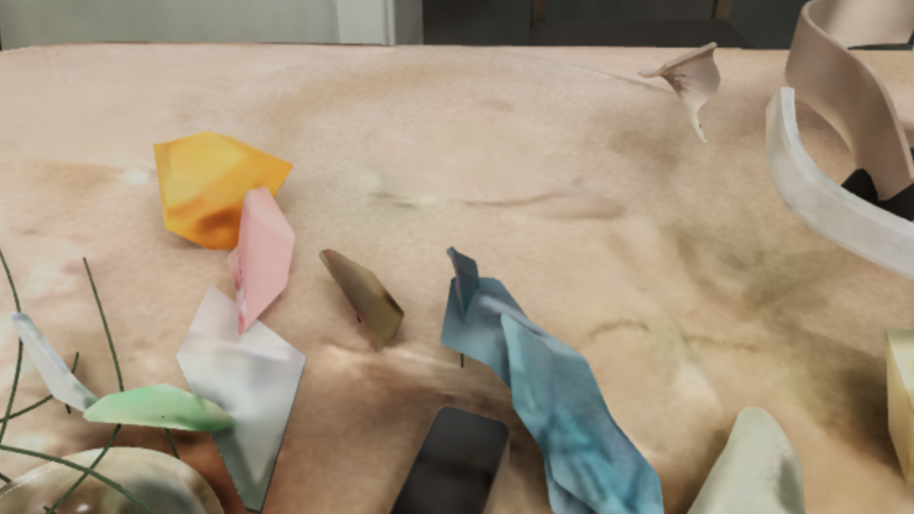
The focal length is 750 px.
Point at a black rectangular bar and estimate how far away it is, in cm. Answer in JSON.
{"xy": [423, 511], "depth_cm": 20.1}
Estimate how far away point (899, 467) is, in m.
0.233
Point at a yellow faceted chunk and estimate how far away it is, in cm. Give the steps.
Pixel: (205, 199)
Endpoints: (185, 237), (232, 137)
Span in pixels = sqrt((232 - 185)**2 + (237 - 137)**2) = 110 px
Actual span ~ 4.7 cm
Distance from the camera = focal length * actual span / span in pixels = 750 * 4.7 / 110 = 32.0 cm
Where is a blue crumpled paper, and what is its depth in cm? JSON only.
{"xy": [569, 395], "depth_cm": 21.4}
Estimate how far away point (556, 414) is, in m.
0.211
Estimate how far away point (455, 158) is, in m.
0.387
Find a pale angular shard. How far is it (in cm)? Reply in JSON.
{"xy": [216, 365], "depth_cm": 27.0}
